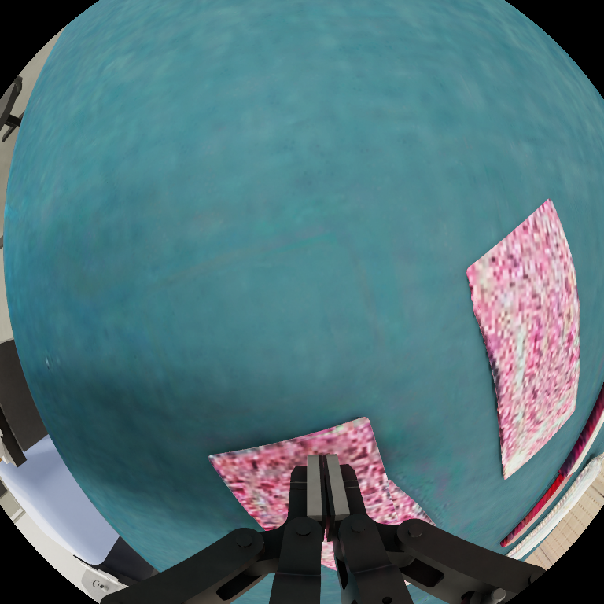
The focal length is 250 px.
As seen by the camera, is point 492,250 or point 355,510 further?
point 492,250

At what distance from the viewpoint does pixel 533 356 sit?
0.099m

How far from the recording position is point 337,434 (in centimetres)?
10.5

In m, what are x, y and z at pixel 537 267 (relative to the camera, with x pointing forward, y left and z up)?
(0.094, -0.129, 0.019)

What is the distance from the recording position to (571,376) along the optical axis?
0.102 metres

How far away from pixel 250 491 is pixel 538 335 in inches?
7.36

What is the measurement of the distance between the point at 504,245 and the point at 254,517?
21.2 cm

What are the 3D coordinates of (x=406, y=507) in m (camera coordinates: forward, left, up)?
(0.115, -0.068, -0.135)

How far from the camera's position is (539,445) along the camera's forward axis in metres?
0.110

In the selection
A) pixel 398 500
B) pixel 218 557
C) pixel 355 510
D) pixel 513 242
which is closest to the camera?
pixel 218 557

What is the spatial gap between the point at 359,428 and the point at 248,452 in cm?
5.6

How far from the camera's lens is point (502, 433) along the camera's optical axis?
0.106 meters

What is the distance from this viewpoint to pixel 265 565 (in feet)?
0.154

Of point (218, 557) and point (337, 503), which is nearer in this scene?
point (218, 557)

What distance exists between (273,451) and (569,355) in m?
0.204

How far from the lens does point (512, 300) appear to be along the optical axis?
0.096 m

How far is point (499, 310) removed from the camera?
0.097 m
